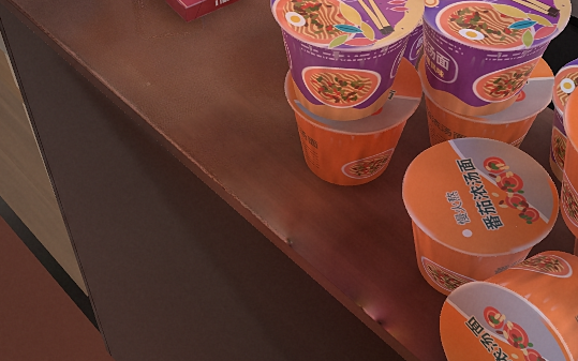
how far away is pixel (409, 195) from the camera in this shot
Give it in centimeters. Leave out the unit. Answer: 71.5
What is the distance between the camera and the orange noodle cup at (507, 352)? Give it in centimeters. Leave out the unit. Answer: 64.1
In this picture, how far from the camera is pixel (513, 45)? Give it in centimeters. Leave out the unit. Answer: 68.3
For this image, determine the depth of pixel (454, 322). Give it in centimeters. Leave out the unit. Answer: 68.5
